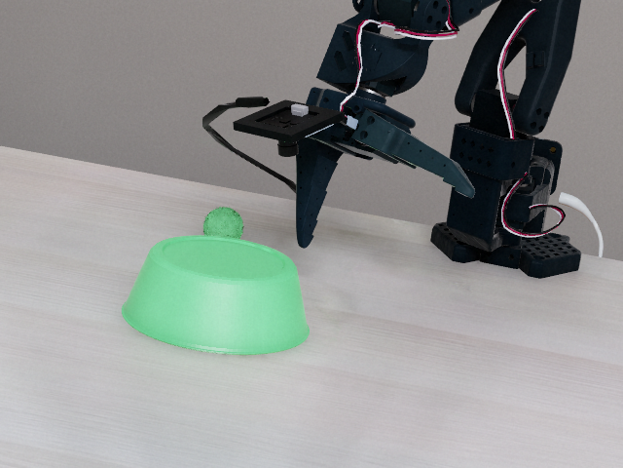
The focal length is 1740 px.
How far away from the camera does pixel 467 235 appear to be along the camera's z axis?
1.23 meters

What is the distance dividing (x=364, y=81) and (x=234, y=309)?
184mm

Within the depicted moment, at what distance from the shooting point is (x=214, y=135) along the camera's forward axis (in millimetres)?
1167

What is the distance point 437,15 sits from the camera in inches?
42.95

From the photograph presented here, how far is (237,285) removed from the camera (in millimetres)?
1003

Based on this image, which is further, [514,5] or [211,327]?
[514,5]

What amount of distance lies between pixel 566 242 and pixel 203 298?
0.38 m

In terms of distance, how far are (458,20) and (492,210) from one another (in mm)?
157

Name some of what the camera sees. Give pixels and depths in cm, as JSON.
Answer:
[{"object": "green bowl", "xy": [207, 314], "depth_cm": 100.1}]

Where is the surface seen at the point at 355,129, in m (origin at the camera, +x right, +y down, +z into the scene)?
(0.027, -0.065, 1.075)

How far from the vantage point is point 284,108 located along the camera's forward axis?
1.07m

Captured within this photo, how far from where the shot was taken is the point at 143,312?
1.02 metres

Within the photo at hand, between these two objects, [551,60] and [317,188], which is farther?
[551,60]

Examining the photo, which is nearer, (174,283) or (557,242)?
(174,283)

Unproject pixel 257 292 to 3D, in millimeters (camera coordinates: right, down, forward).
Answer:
(-31, 34, 1008)

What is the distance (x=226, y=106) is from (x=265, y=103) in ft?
0.11

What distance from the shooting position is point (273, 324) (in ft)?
3.33

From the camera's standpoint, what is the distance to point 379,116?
1074 millimetres
